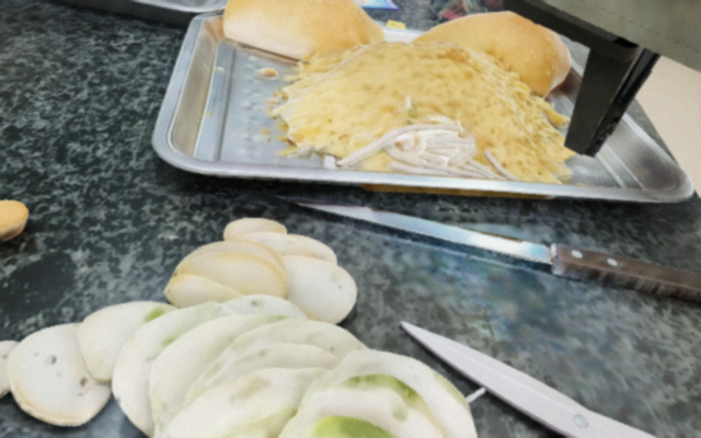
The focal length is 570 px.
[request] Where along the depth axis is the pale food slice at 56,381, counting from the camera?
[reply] 9.3 inches
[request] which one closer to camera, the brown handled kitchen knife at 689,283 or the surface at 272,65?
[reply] the brown handled kitchen knife at 689,283
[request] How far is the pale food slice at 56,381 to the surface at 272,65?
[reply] 14.2 inches
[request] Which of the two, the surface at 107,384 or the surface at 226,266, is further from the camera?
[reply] the surface at 226,266
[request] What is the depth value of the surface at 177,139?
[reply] 14.7 inches
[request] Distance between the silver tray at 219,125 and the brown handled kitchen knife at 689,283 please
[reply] 13.1 inches
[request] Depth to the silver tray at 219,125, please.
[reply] 16.7 inches
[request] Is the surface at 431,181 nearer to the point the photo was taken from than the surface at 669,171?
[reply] yes
